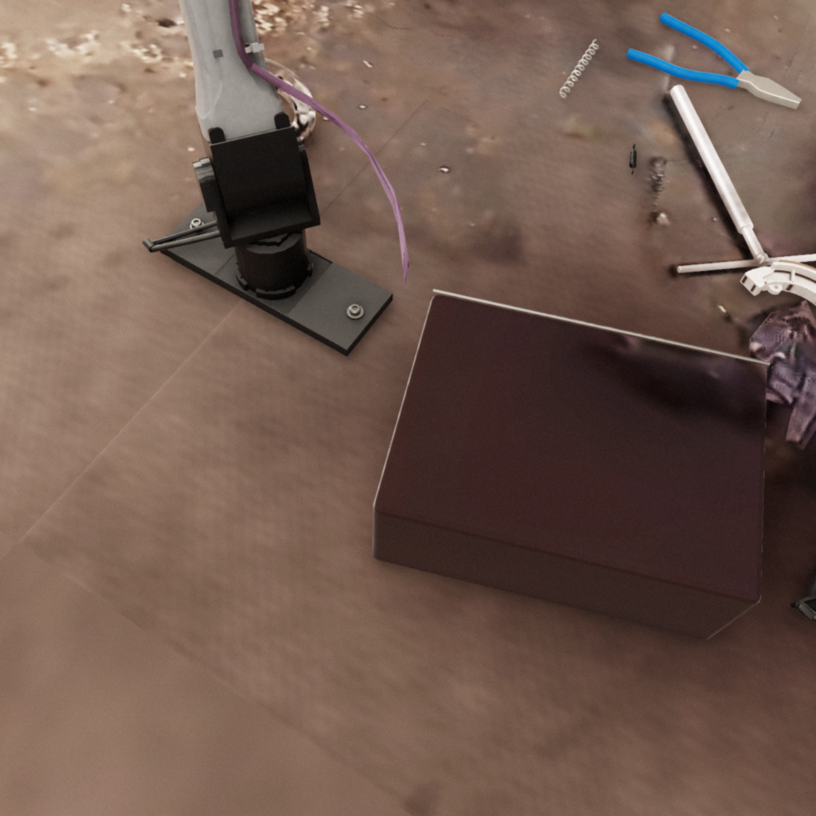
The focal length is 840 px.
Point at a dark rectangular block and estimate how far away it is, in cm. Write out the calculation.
Location: (527, 435)
Endpoints: (397, 420), (762, 509)
Size in the image = √((762 − 397)² + (509 − 420)²) = 376 px
Physical size ≈ 25.7 cm
Depth = focal length × physical size / size in the image = 840 × 25.7 / 376 = 57.4 cm
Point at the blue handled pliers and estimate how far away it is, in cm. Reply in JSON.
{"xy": [793, 101], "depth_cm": 91.3}
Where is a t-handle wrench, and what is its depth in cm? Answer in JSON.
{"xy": [676, 94], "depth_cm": 90.7}
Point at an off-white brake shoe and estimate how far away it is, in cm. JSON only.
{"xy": [783, 271], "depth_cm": 78.3}
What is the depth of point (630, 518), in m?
0.562
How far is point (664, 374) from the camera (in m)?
0.621
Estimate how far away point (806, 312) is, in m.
0.776
